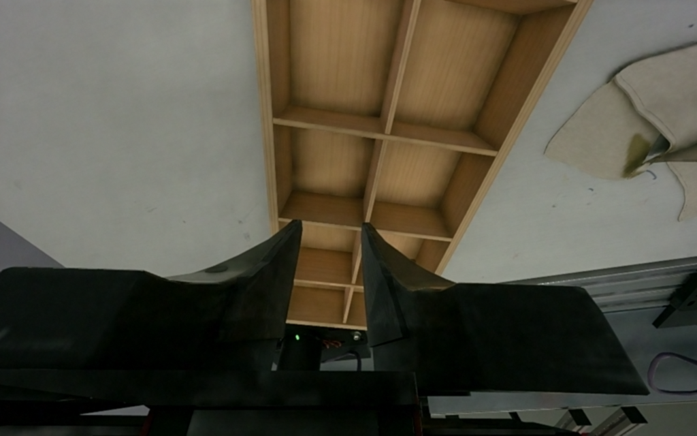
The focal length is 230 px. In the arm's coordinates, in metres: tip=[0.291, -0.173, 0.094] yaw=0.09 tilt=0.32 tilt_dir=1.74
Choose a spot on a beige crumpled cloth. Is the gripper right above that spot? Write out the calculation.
Beige crumpled cloth: pixel (636, 104)
Going straight down, the gripper lands at: (337, 163)
Gap right in the picture: about 0.217 m
Gap up in the picture: about 0.060 m
Picture right, in the arm's axes = (cos(yaw), sin(yaw)) = (cos(0.09), sin(0.09)) = (0.996, 0.090)
Picture up, in the arm's axes = (-sin(yaw), cos(yaw)) = (-0.090, 0.996)
Move = gap right * picture right + gap up * picture up = 0.217 * (0.996, 0.090) + 0.060 * (-0.090, 0.996) = (0.211, 0.079) m
New position = tip + move = (0.291, -0.173) + (0.211, 0.079) = (0.502, -0.094) m
Length of the move = sqrt(0.211^2 + 0.079^2) = 0.225 m
Lined up (within 0.02 m)? 0.225 >= 0.02, so no
